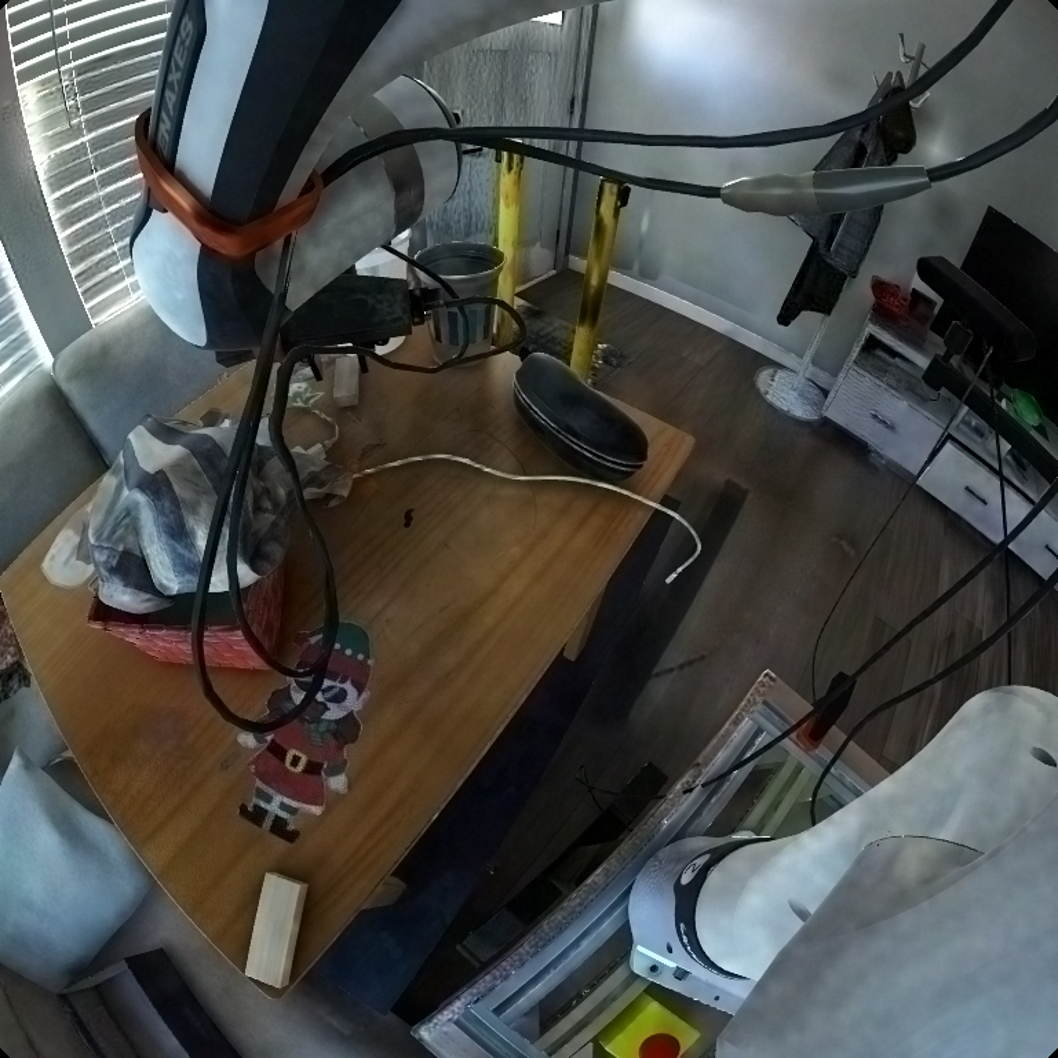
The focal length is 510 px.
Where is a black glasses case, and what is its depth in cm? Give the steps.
Pixel: (597, 437)
Endpoints: (548, 449), (595, 391)
Size in pixels = √((595 - 548)² + (449 - 391)²) = 75 px
Actual size ≈ 6.7 cm
Distance = focal length · actual size / size in pixels = 510 · 6.7 / 75 = 45.6 cm
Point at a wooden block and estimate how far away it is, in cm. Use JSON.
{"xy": [342, 379], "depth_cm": 50.9}
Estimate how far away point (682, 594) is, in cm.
148.1
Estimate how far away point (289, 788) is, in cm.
28.2
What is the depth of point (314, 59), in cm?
6.4
